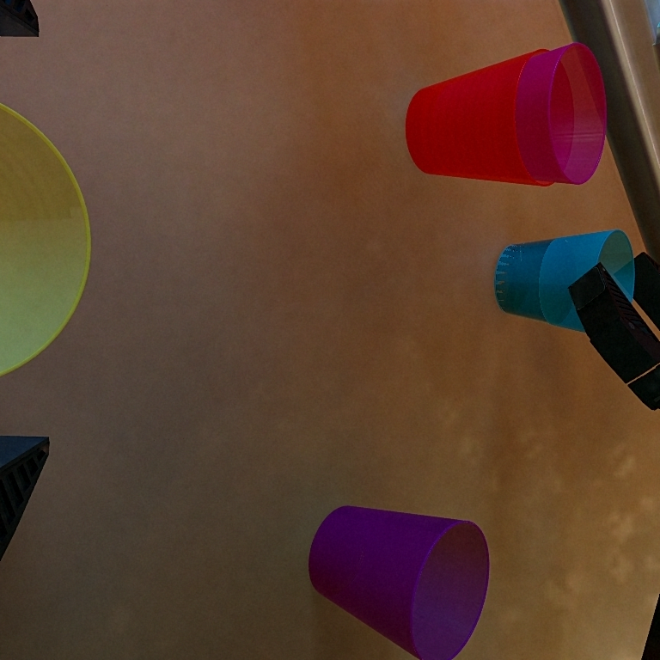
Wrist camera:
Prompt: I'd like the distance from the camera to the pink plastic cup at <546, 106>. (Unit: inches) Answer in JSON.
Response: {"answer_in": 15.4}

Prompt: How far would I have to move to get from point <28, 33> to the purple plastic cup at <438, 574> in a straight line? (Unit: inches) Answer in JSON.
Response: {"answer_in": 14.5}

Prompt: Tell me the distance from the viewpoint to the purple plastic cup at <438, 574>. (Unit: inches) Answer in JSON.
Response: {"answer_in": 17.4}

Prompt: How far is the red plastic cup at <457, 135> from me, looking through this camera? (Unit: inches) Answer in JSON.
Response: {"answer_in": 17.1}

